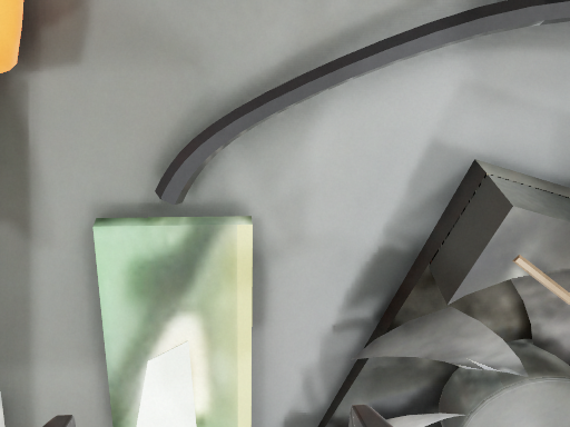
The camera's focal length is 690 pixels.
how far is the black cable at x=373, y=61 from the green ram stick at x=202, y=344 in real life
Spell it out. Sixty-seven millimetres
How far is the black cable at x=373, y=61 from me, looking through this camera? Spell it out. One hundred fifteen millimetres
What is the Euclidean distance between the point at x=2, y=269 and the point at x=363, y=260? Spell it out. Seventy-two millimetres
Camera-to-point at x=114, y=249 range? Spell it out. One hundred thirty-one millimetres
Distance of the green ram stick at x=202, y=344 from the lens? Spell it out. One hundred forty-two millimetres
